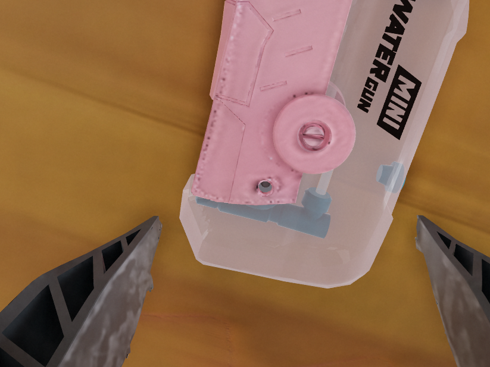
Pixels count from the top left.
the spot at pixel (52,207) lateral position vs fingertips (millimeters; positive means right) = -79
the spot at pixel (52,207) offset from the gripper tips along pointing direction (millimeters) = 16
